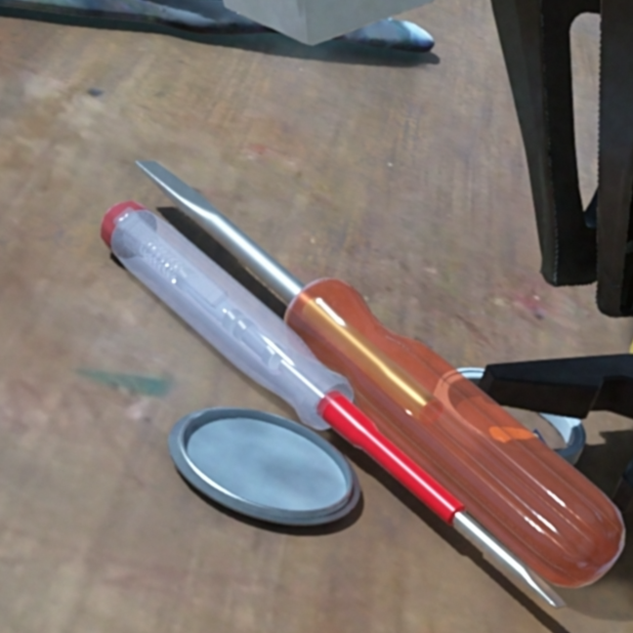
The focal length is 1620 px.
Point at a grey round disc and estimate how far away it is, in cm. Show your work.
Pixel: (269, 485)
Opposite edges: (170, 434), (358, 497)
Apparent size = √((358 - 170)² + (497 - 434)²) = 198 px
Real size ≈ 3.8 cm
Distance from the camera = focal length × real size / apparent size = 1620 × 3.8 / 198 = 31.1 cm
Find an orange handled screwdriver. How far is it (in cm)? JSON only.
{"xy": [397, 395], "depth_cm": 32.7}
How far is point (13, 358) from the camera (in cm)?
31.7
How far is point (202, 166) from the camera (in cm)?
43.5
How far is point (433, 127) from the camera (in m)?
0.528
